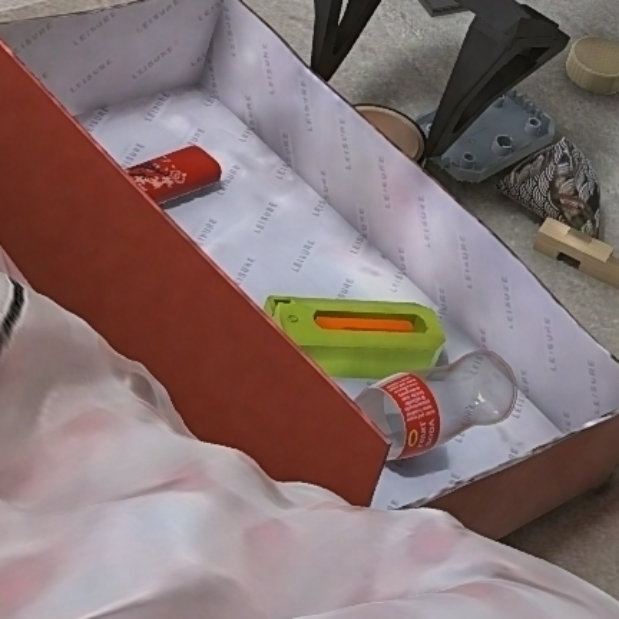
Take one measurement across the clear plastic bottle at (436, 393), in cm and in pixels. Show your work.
Actual size ≈ 3.0 cm
Endpoints: (426, 368), (454, 437)
Apparent size = √((454 − 426)² + (437 − 368)²) = 74 px
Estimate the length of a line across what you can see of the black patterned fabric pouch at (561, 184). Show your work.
Actual size ≈ 3.5 cm
Endpoints: (542, 217), (581, 153)
Apparent size = √((581 − 542)² + (217 − 153)²) = 75 px
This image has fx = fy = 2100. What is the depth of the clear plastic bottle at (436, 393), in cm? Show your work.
Distance = focal length × actual size / apparent size = 2100 × 3.0 / 74 = 85.1 cm
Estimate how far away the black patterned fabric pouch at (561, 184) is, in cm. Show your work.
Distance = focal length × actual size / apparent size = 2100 × 3.5 / 75 = 98.0 cm
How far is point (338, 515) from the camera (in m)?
0.596
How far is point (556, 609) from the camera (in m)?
0.548
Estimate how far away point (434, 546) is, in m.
0.594
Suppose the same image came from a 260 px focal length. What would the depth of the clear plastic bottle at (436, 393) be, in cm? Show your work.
Distance = focal length × actual size / apparent size = 260 × 3.0 / 74 = 10.5 cm
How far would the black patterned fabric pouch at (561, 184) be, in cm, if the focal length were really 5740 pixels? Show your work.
Distance = focal length × actual size / apparent size = 5740 × 3.5 / 75 = 267.9 cm
